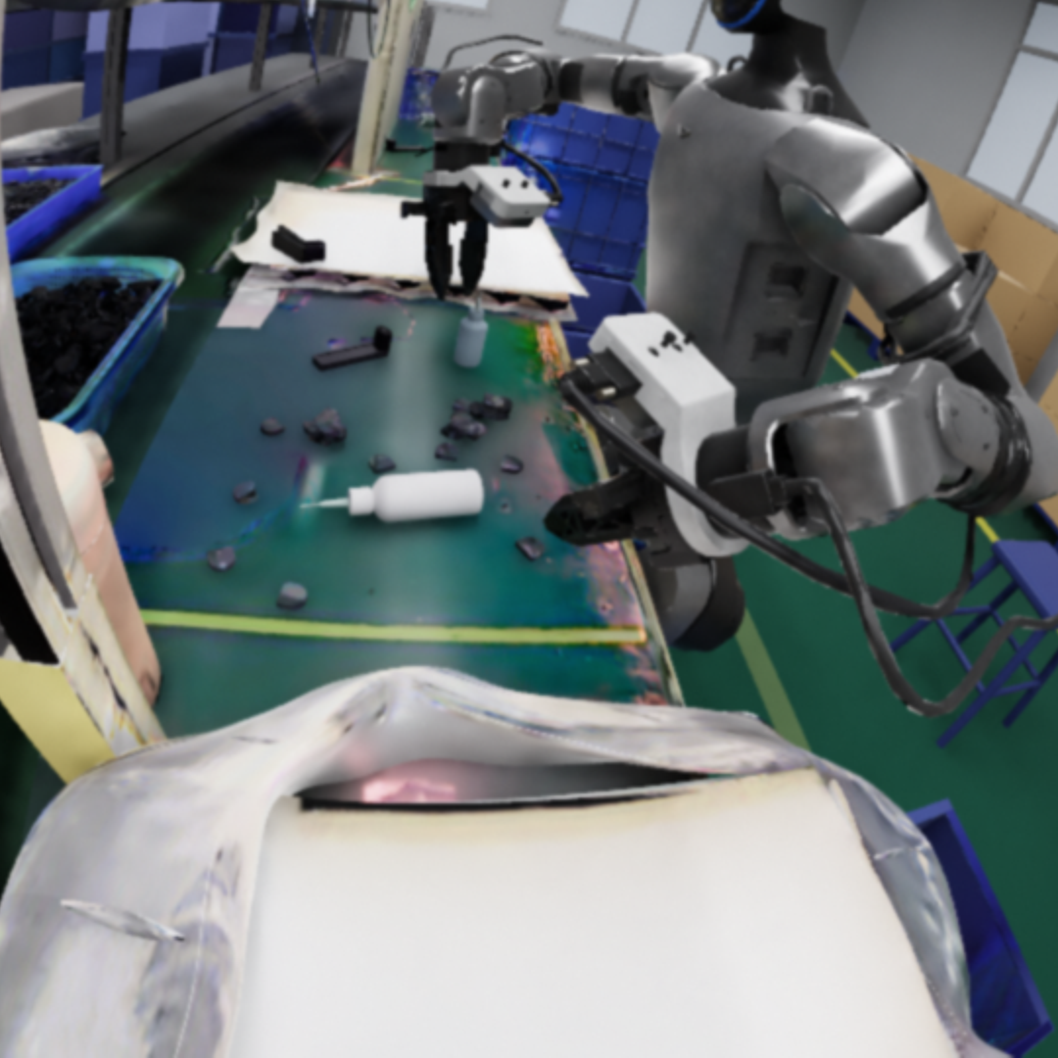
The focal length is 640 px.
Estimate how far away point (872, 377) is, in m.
0.27
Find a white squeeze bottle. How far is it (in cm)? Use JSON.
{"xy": [455, 486], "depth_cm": 43.7}
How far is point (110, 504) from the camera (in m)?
0.37
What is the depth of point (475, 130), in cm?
45.4
